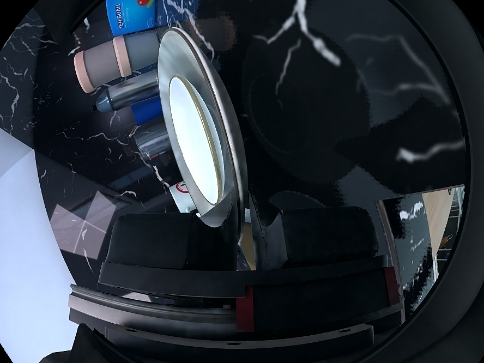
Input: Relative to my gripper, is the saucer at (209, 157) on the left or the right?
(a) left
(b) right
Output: (a) left
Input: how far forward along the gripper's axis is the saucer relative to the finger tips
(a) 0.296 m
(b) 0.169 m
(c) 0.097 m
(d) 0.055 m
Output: (d) 0.055 m
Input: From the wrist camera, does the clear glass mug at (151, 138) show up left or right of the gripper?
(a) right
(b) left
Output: (b) left
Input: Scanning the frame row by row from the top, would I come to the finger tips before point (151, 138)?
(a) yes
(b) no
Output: (b) no
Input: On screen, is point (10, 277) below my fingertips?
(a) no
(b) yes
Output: (b) yes
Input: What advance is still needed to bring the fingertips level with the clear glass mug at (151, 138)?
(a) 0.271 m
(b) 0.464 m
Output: (a) 0.271 m
